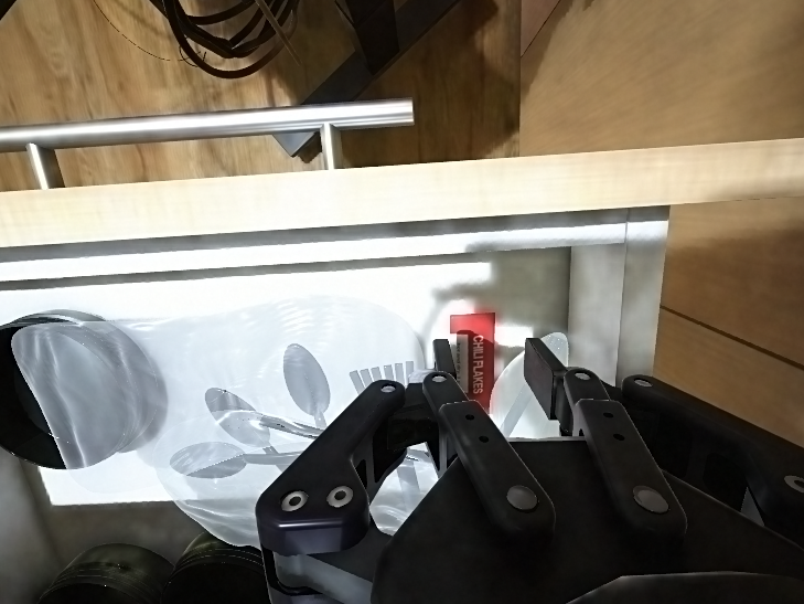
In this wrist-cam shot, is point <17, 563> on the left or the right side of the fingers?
left
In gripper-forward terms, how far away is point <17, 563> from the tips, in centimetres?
2.0
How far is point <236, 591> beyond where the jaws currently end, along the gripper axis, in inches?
1.4
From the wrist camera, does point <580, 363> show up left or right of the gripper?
right
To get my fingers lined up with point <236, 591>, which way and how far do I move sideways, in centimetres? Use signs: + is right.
-17.3
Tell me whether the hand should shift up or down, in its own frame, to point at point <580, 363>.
down
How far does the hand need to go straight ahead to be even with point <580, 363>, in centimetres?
2.0
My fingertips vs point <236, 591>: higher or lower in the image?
higher
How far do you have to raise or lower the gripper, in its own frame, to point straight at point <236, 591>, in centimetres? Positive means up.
-21.3
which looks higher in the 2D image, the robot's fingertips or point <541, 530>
the robot's fingertips
